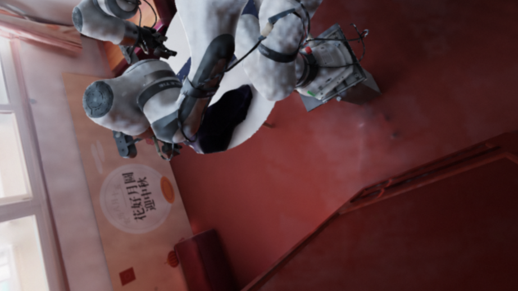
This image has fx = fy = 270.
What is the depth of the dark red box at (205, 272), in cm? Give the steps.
True span ≈ 36.4 cm
Opposite edges: (183, 280), (227, 265)
Apparent span = √((227 - 183)² + (280 - 265)²) = 46 px
Distance from the camera = focal length · true span / apparent span = 270 · 36.4 / 46 = 213.7 cm
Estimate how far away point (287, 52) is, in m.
0.616
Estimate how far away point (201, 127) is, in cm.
115.3
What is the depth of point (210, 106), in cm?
115.0
